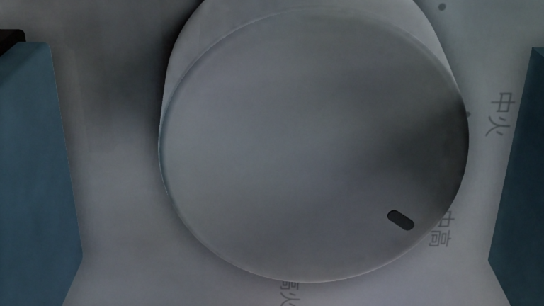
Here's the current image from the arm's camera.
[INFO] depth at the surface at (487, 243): 9.8 centimeters
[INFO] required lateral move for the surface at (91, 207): left
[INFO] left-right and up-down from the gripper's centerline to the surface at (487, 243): right by 3.2 centimeters, down by 2.3 centimeters
